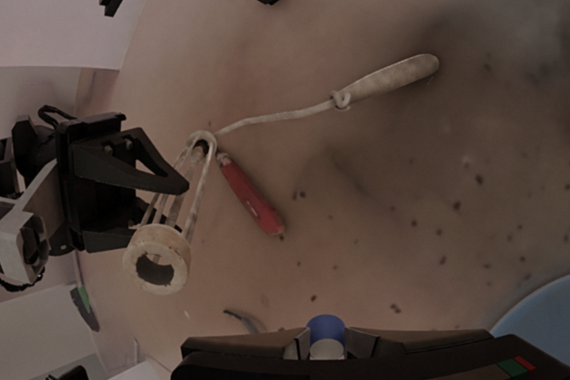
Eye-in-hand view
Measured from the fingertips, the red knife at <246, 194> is 0.288 metres away.
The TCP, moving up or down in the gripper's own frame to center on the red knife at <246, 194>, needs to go 0.081 metres up.
